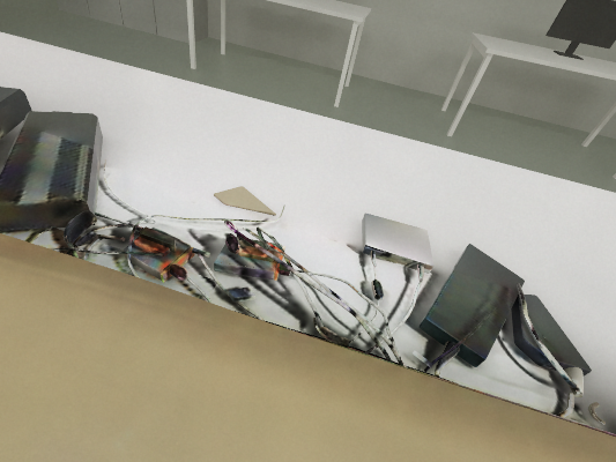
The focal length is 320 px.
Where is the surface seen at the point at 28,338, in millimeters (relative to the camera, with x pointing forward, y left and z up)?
(342, 307, -119)

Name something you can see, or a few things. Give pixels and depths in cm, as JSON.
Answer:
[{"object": "electronic module", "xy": [151, 239], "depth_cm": 46.1}, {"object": "flat grey box", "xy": [385, 243], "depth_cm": 56.5}, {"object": "big adapter", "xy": [476, 289], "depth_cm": 51.3}, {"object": "power supply", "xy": [38, 163], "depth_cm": 50.7}]

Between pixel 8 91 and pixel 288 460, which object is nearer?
pixel 288 460

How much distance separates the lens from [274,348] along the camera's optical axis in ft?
1.261

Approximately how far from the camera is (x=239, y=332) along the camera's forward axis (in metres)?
0.391

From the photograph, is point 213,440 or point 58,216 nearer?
point 213,440

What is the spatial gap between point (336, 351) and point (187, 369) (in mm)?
173

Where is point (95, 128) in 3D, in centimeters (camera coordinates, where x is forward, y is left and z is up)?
(62.8, 42.6, 20.4)

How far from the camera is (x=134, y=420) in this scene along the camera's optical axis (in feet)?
1.004

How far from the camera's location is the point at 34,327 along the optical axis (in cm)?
35.2

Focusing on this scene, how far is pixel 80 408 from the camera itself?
12.01 inches

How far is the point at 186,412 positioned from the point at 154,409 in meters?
0.032

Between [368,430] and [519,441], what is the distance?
16.9 cm

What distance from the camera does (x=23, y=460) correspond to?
0.884 feet

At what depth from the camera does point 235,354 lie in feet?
1.221

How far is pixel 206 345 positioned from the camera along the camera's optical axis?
1.224ft

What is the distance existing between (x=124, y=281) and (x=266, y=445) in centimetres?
26.5

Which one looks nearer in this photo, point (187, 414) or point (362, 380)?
point (187, 414)
